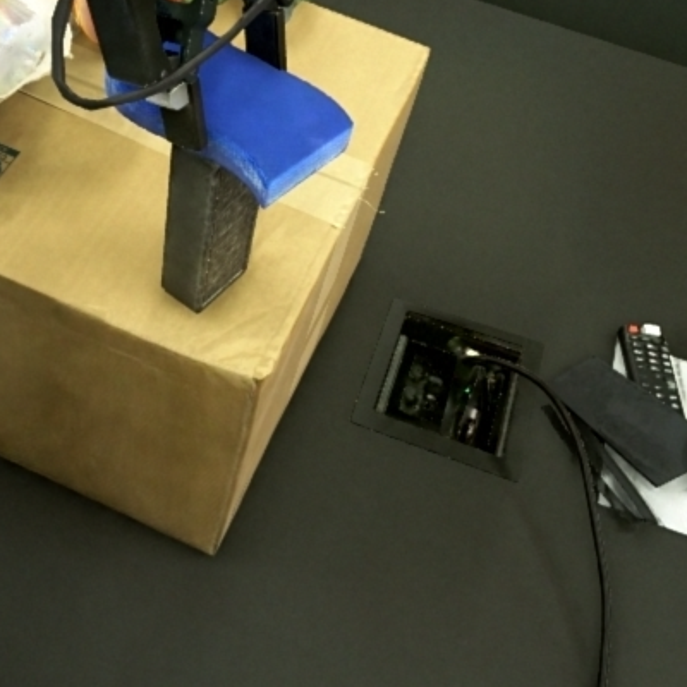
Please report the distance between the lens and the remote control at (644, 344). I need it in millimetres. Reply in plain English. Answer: I'd say 978 mm.
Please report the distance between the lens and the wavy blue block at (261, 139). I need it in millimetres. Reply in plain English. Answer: I'd say 462 mm.
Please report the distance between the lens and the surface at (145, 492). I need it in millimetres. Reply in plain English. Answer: I'd say 737 mm.
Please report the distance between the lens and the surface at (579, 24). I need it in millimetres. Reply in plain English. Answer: I'd say 1360 mm.
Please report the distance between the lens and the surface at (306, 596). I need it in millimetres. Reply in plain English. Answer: I'd say 775 mm.
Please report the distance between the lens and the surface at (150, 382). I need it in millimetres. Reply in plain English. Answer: I'd say 610 mm.
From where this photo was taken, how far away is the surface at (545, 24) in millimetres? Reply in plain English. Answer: It's roughly 1286 mm from the lens.
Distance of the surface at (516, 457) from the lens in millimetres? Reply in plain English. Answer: Maybe 891 mm.
